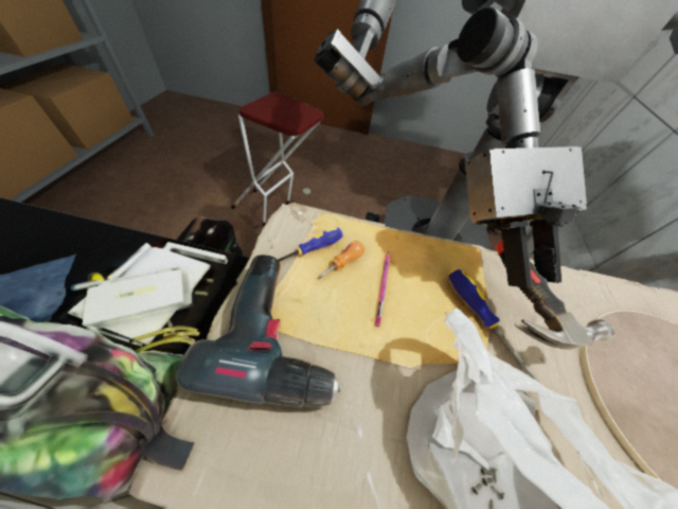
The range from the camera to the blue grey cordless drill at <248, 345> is 30.4 cm.
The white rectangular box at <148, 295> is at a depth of 47.2 cm.
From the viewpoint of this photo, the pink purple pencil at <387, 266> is 43.8 cm away.
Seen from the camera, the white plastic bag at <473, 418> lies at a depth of 31.9 cm.
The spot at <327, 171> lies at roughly 198.8 cm from the camera.
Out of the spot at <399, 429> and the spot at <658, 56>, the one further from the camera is the spot at <658, 56>.
